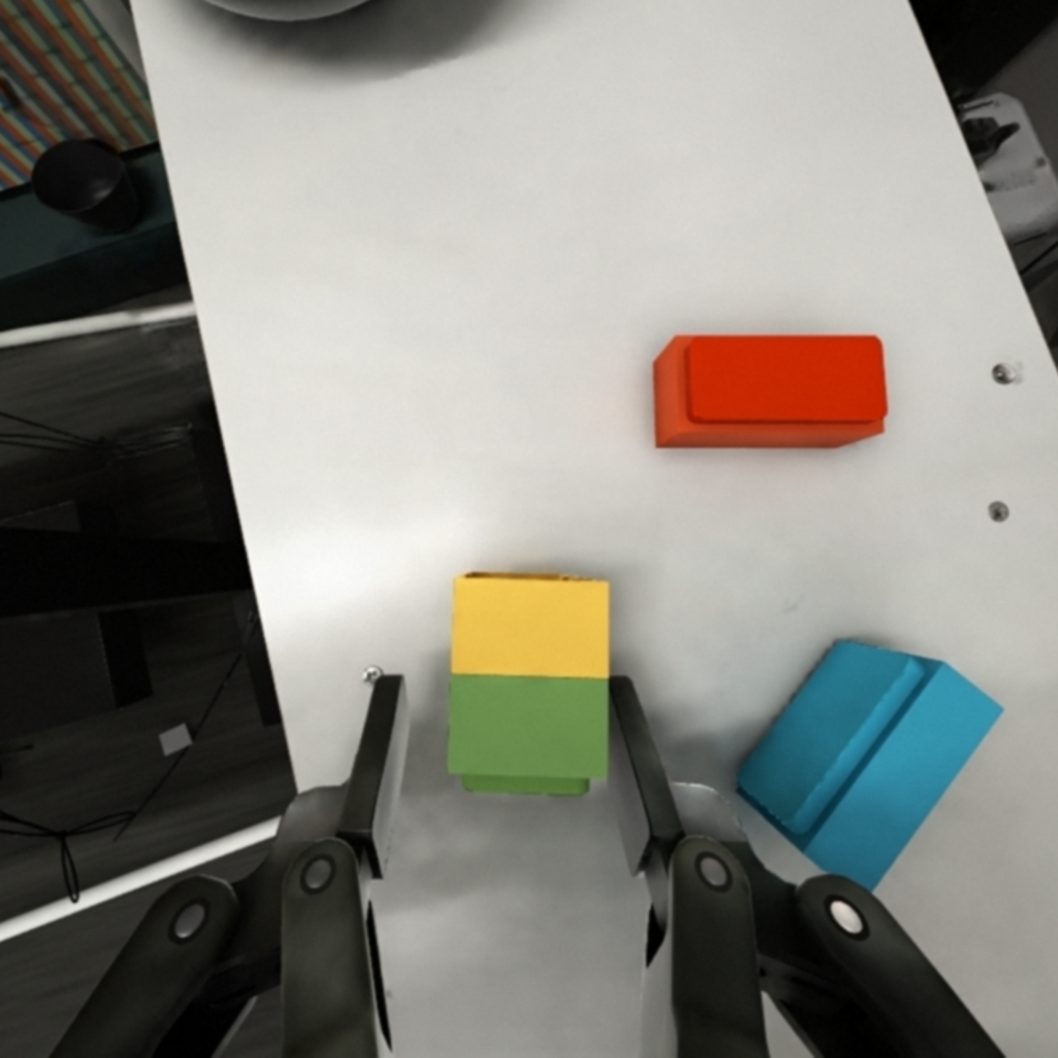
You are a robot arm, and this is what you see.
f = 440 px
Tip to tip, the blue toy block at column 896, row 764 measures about 6.3 centimetres.
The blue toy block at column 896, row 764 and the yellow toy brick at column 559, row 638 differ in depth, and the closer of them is the yellow toy brick.
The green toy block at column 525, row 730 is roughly 3.2 centimetres across.
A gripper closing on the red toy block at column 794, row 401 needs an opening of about 3.7 centimetres.
